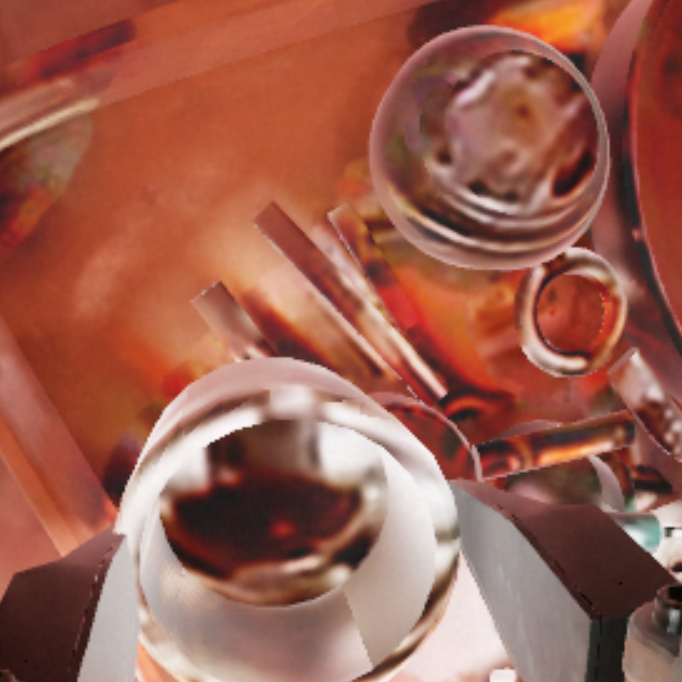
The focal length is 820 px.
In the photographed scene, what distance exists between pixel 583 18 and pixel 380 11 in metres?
0.066

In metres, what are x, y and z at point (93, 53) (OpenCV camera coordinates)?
(-0.057, -0.068, 0.178)

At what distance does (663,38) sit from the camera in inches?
8.63

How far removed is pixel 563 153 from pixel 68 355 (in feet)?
0.459

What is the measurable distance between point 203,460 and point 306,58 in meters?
0.122

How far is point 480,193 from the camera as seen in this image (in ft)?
0.615

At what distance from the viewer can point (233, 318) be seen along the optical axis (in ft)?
0.680

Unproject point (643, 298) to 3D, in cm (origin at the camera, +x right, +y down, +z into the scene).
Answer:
(8.1, -1.1, 21.0)

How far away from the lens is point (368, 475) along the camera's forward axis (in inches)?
6.10

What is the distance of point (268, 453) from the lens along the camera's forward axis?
15.2 cm

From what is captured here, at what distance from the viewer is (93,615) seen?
8.4 cm

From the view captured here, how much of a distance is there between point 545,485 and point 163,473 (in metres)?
0.148

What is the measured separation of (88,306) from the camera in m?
0.216

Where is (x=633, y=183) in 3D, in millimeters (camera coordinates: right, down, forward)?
(77, -40, 203)

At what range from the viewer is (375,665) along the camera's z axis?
0.395 feet

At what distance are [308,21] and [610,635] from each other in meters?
0.173

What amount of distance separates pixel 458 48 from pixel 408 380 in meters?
0.086

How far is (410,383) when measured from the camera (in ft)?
0.709
